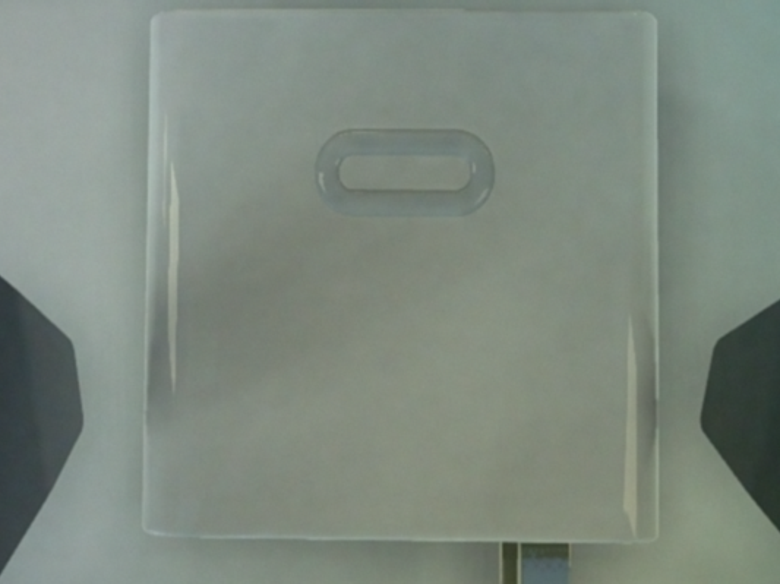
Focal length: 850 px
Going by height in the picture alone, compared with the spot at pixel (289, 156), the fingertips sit lower.
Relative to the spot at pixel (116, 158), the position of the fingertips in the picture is lower.
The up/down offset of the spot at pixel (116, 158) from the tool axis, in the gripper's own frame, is 18 millimetres up.
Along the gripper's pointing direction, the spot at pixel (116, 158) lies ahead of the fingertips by 33 millimetres.
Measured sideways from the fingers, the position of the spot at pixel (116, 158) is 39 millimetres left.
